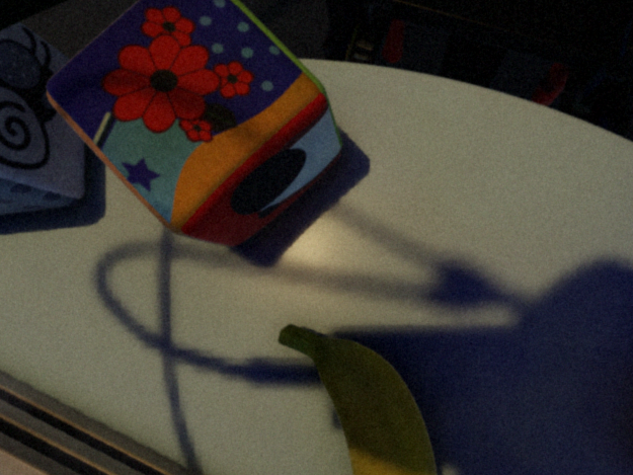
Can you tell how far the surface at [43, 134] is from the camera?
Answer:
That's 23.2 cm.
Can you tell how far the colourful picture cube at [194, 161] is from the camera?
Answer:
That's 17.0 cm.
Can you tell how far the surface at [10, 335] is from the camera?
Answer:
That's 26.2 cm.
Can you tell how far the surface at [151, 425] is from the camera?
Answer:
That's 24.6 cm.
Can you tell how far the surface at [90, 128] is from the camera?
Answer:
That's 17.7 cm.
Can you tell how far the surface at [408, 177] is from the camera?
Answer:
That's 24.1 cm.
